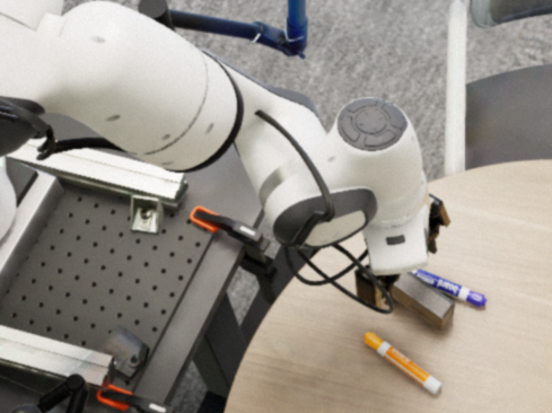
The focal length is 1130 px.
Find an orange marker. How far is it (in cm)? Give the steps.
Location: (425, 376)
Edges: (380, 345), (438, 389)
Size in the image = sqrt((438 - 380)^2 + (389 - 345)^2) = 73 px
Actual size ≈ 9.6 cm
Distance = focal length * actual size / size in the image = 1130 * 9.6 / 73 = 148.6 cm
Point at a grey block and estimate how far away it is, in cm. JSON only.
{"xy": [429, 304], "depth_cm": 147.5}
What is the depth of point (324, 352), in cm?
150.5
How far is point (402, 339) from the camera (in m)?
1.511
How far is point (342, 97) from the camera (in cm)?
248.7
